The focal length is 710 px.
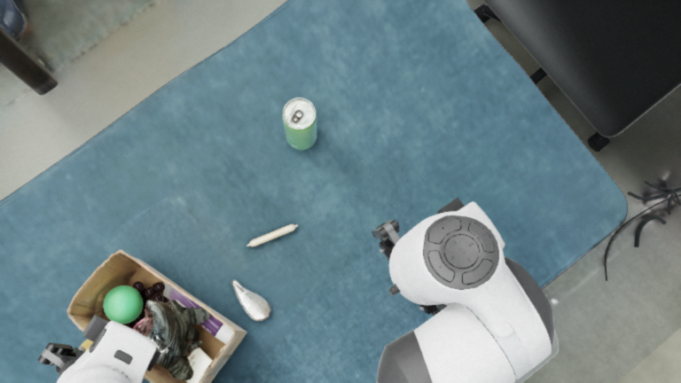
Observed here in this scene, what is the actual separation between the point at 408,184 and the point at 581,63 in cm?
64.0

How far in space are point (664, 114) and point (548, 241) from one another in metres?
1.080

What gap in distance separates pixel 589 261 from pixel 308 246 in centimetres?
109.6

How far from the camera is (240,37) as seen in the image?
53.36 inches

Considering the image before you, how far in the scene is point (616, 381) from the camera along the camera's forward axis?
1.992m

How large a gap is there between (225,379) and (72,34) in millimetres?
1344

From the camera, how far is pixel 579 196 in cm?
131.7

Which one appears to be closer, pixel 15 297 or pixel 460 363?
pixel 460 363

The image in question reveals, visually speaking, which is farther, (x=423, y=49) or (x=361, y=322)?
(x=423, y=49)

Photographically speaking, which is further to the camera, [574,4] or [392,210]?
[574,4]

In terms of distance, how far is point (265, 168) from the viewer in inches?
51.56

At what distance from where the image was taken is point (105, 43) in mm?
2132

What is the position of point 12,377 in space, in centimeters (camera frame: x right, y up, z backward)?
(-56.5, -32.1, -122.9)

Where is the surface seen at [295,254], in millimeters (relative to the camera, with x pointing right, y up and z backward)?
(-81, -113, -1282)

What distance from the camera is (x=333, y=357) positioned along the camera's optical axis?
49.23 inches

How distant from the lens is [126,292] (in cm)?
116.9

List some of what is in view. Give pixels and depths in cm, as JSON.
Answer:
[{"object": "green can", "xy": [306, 135], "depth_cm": 121.5}, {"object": "cream rod", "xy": [285, 230], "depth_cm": 127.7}, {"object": "green ball", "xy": [125, 300], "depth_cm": 116.0}, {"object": "grey striped toy", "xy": [173, 322], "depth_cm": 114.9}]

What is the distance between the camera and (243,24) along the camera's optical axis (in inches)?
84.87
